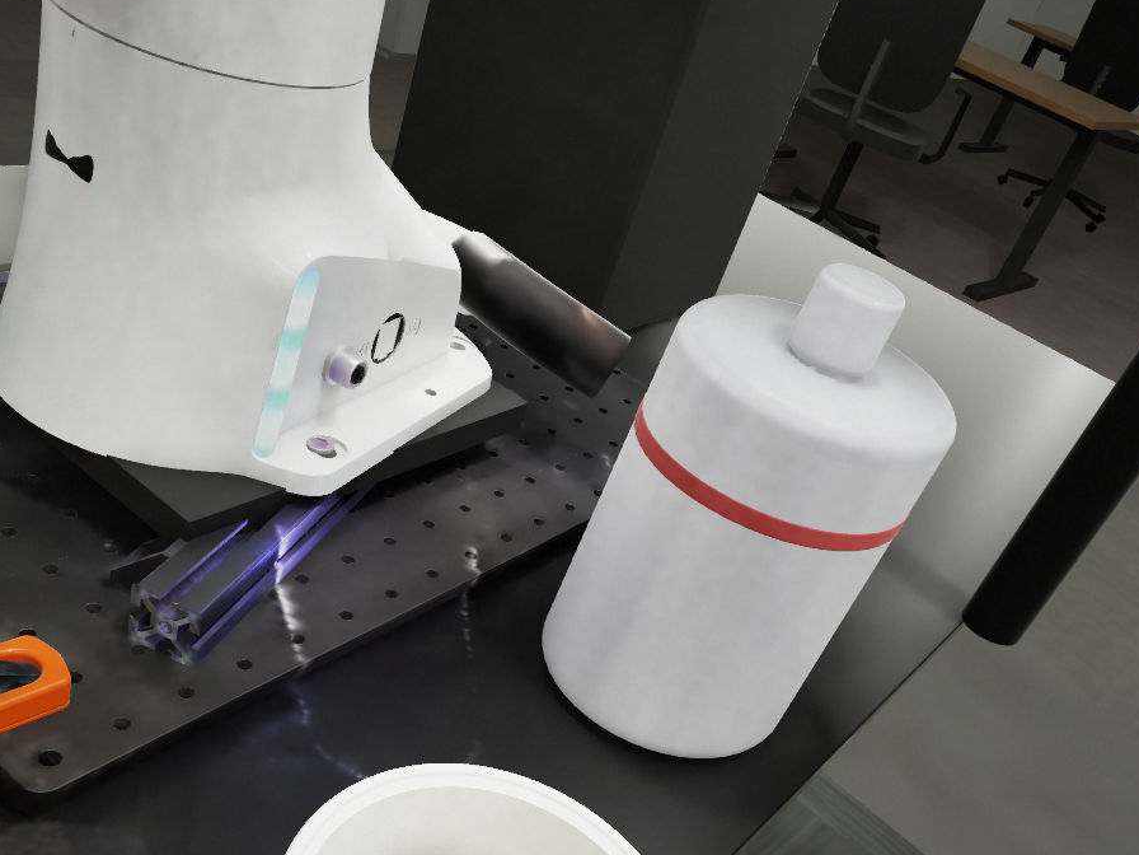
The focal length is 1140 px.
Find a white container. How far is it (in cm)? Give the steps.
Location: (744, 582)
Endpoints: (605, 728), (879, 276)
Size in the image = √((879 - 605)² + (728 - 276)²) = 529 px
Real size ≈ 19.5 cm
Depth = focal length × real size / size in the image = 1140 × 19.5 / 529 = 42.0 cm
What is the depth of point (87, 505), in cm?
44.7
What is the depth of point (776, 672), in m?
0.435
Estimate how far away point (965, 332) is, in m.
1.033
